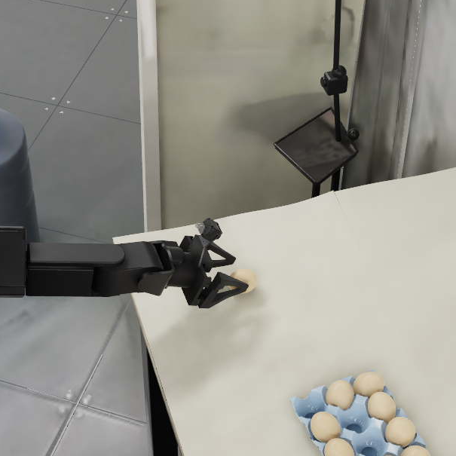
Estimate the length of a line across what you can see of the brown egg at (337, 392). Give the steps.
Physical size ≈ 4.0 cm
Edge pixels: (327, 390), (353, 397)
Size in pixels = √((353 − 327)² + (397 − 390)²) = 27 px
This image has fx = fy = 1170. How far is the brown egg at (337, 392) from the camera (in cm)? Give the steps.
Distance from the camera = focal length × physical size ÷ size in pixels = 1170 × 4.0 ÷ 27 = 173.3 cm
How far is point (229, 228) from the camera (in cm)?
207.2
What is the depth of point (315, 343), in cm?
188.2
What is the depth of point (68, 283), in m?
1.81
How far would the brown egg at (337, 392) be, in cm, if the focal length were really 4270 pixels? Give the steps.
Distance from the camera = focal length × physical size ÷ size in pixels = 4270 × 4.0 ÷ 27 = 632.6 cm
